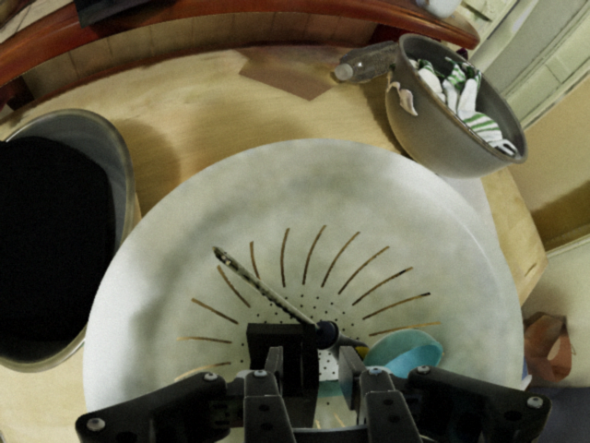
camera-to-screwdriver at (x=328, y=340) distance:
16.7 cm
point (x=237, y=149) vs the flat brown sheet at (x=286, y=71) nearer:
Point (x=237, y=149)
more distant: point (x=68, y=158) or the paper bag at (x=543, y=341):
The paper bag at (x=543, y=341)
d(the screwdriver at (x=328, y=340), the paper bag at (x=543, y=341)):
192.7 cm
point (x=435, y=154) z distance from camera:
29.1 cm
point (x=321, y=39) → point (x=237, y=149) length:
42.6 cm
point (x=123, y=197) depth value:
22.2 cm
point (x=321, y=39) range from camera:
51.1 cm
